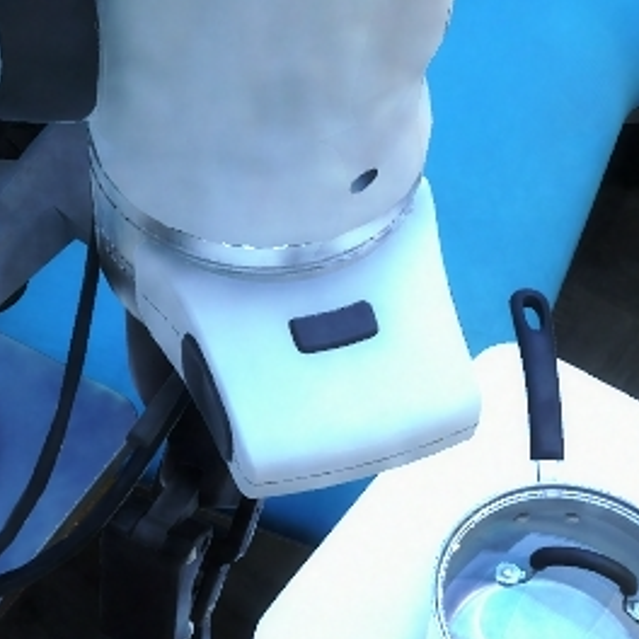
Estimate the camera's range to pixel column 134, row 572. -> 450 millimeters
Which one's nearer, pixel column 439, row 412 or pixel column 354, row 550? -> Pixel column 439, row 412
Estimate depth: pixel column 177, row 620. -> 460 millimeters
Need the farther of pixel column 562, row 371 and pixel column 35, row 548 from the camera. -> Pixel column 562, row 371
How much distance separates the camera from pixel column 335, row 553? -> 1071 millimeters
